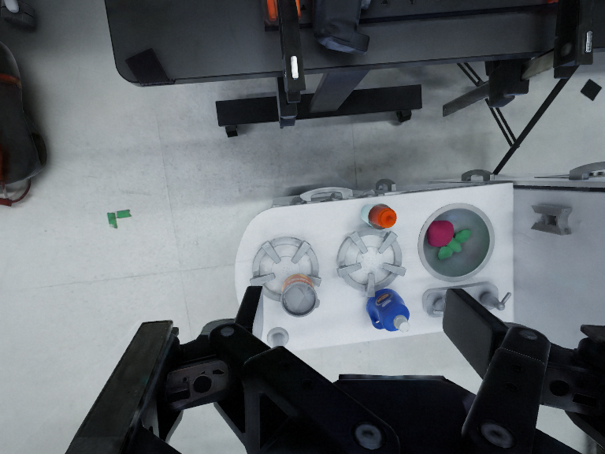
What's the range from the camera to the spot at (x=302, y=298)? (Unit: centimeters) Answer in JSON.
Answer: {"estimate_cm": 60.3}
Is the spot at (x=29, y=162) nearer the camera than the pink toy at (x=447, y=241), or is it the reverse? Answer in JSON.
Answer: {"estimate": "pink toy at (x=447, y=241)"}
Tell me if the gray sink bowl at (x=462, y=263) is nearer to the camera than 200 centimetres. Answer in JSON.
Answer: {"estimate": true}
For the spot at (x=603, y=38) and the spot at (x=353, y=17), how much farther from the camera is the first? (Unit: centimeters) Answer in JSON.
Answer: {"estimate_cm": 5.7}
